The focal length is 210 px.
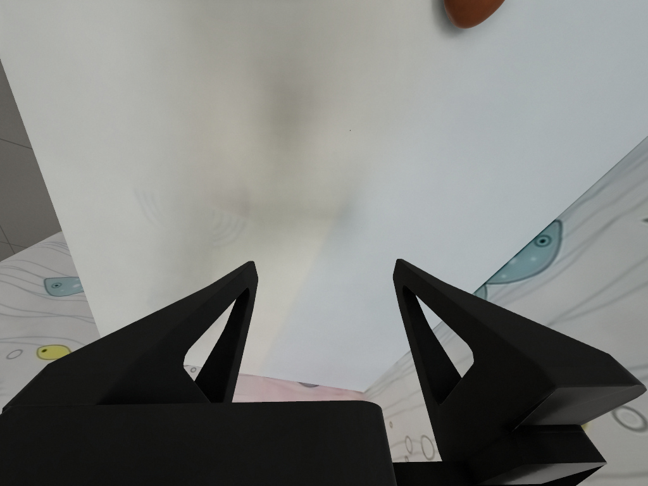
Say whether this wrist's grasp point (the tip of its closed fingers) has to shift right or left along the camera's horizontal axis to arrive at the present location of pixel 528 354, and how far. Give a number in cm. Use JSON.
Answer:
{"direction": "right", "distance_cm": 4.3}

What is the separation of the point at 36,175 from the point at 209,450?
1.559 m

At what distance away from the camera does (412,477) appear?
0.062m

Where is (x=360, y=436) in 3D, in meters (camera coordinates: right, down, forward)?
(0.006, 0.031, 0.034)

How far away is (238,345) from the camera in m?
0.095

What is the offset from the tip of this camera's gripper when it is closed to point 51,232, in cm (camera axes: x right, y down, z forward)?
(-139.7, -6.8, 96.2)

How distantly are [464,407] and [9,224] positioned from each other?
74.47 inches

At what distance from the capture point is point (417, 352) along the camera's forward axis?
93 mm

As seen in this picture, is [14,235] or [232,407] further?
[14,235]

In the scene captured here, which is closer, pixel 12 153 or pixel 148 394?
pixel 148 394

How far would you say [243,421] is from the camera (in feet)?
0.119

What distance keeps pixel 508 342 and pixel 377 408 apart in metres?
0.036

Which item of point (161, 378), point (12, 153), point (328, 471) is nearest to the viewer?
point (328, 471)

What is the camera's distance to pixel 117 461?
3.3 centimetres

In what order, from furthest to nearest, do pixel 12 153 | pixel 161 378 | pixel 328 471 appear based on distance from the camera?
pixel 12 153, pixel 161 378, pixel 328 471

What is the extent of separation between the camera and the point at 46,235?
1090 mm

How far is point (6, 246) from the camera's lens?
3.675 feet

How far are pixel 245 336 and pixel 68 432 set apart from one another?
0.226 ft

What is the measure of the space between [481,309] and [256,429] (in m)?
0.066

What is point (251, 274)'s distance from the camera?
0.360ft

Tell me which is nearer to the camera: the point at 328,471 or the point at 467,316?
the point at 328,471

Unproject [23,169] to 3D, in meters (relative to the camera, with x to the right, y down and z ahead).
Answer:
(-1.290, -0.317, 0.906)

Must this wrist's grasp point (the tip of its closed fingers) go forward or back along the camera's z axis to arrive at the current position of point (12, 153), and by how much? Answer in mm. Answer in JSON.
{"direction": "forward", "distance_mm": 751}

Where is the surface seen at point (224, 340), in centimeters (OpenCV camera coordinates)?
(-4.5, 4.4, 9.4)

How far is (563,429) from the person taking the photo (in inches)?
2.00

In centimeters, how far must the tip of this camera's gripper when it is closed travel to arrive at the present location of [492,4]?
19.4

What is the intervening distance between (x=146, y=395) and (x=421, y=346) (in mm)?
95
